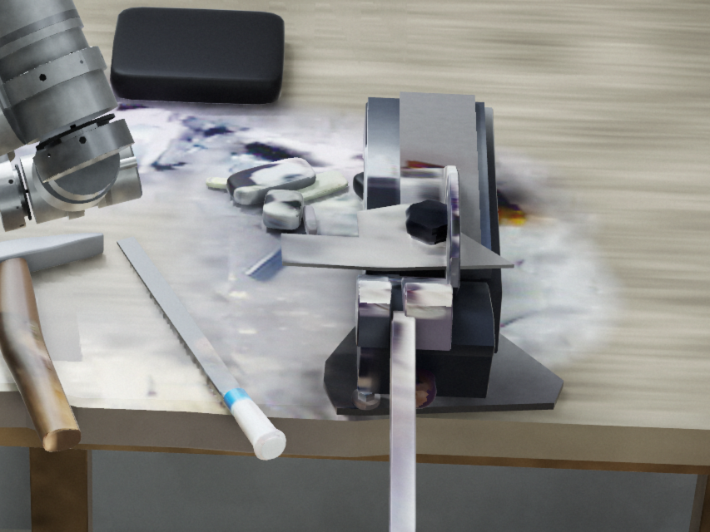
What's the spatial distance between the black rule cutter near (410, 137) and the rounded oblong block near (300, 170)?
About 0.14 meters.
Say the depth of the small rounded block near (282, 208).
About 2.82 meters.
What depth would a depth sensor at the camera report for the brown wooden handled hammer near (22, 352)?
About 2.63 meters.
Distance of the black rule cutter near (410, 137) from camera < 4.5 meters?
Yes.
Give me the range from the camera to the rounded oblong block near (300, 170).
About 2.88 meters.
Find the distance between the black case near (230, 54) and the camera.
About 3.01 meters.
